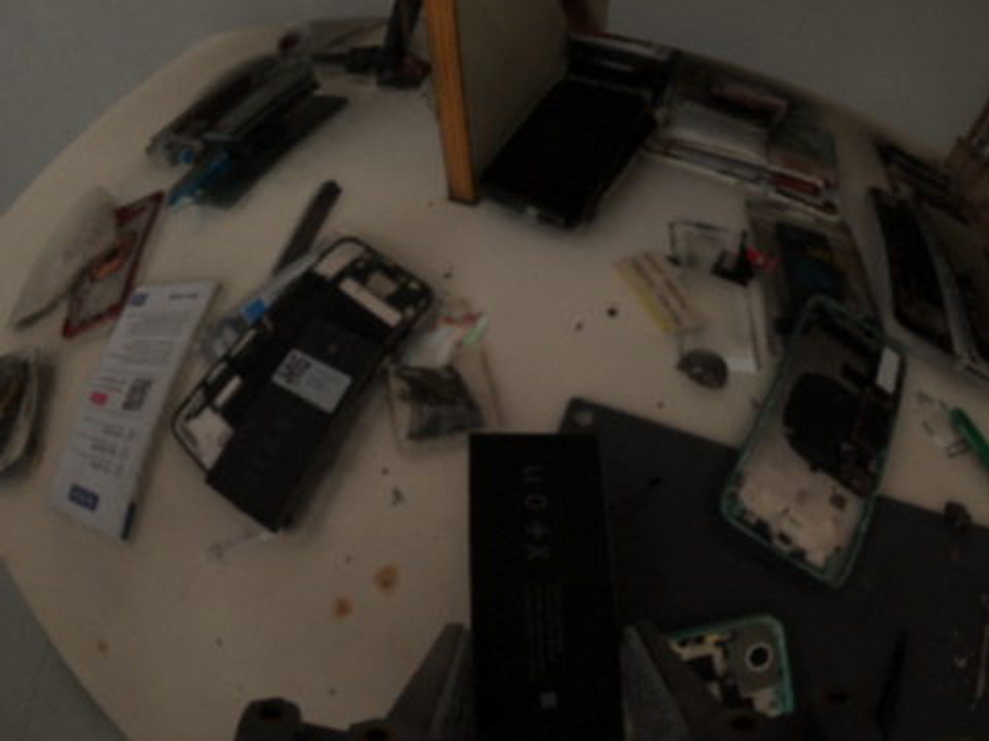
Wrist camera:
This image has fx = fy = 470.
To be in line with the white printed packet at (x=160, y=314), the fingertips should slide 244 millimetres to the left.
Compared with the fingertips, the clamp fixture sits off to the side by 220 millimetres to the left.
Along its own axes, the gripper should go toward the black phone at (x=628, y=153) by 64 millimetres to the right and 251 millimetres up.
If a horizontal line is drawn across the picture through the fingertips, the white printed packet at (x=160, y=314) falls above it.
